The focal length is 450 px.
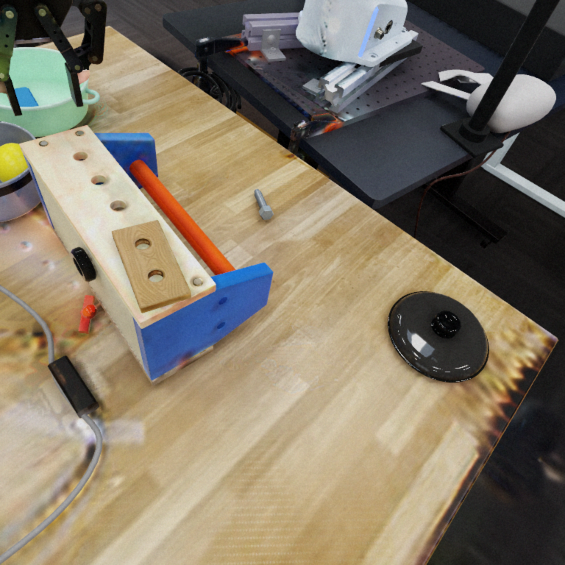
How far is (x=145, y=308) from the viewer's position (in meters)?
0.356

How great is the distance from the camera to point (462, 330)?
52.0 centimetres

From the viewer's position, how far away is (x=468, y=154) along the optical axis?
76.1 centimetres

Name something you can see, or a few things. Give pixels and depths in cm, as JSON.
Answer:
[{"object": "grey cable", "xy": [76, 384], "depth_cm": 42.4}, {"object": "wooden block", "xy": [156, 259], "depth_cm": 38.3}, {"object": "black pot lid", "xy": [441, 341], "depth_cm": 50.7}]

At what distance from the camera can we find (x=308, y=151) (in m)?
0.707

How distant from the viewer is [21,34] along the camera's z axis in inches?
15.74

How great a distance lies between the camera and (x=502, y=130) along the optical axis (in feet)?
2.539

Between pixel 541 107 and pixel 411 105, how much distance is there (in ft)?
0.711

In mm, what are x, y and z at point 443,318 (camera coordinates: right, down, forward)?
(181, 40, 509)

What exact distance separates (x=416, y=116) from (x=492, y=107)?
4.94 inches

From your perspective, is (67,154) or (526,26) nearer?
(67,154)

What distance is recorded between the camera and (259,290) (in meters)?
0.451

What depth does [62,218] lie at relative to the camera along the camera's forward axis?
0.447 meters

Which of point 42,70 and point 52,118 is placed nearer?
point 52,118

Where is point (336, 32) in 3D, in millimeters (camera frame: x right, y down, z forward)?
(87, -404, 734)

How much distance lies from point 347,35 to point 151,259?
561 millimetres

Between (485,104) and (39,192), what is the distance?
65.9cm

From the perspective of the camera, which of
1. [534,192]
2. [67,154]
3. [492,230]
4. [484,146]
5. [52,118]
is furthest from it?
[534,192]
